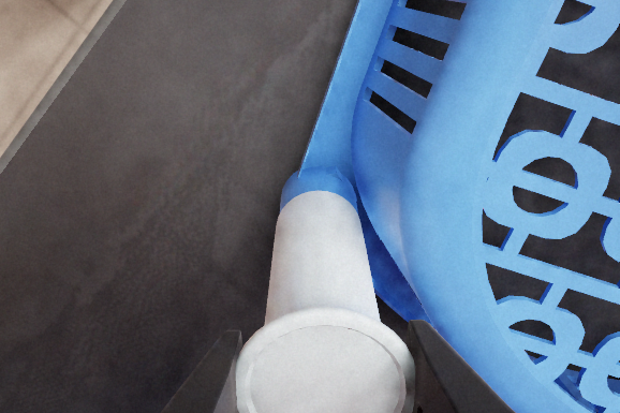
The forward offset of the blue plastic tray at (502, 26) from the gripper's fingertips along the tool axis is 1 in.
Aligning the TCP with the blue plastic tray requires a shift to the right.
